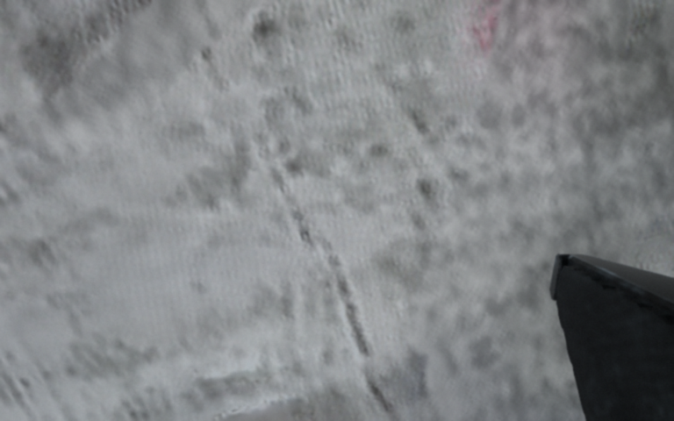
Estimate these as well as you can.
Camera distance of the spot at (x=607, y=341)? Use a full sentence. Answer: The z-distance from the camera to the spot at (x=607, y=341) is 6.4 centimeters.
camera to the spot at (x=616, y=282) distance pls
Use a full sentence. Answer: Judging by eye, the spot at (x=616, y=282) is 6.4 centimeters from the camera.
Give me the range from the camera to the spot at (x=620, y=309). Use a full sentence. Answer: The estimated depth of the spot at (x=620, y=309) from the camera is 6.1 centimeters.
Distance of the spot at (x=592, y=373) relative to the spot at (x=655, y=420)? Use a full sentence. Answer: The spot at (x=655, y=420) and the spot at (x=592, y=373) are 1.3 centimeters apart.
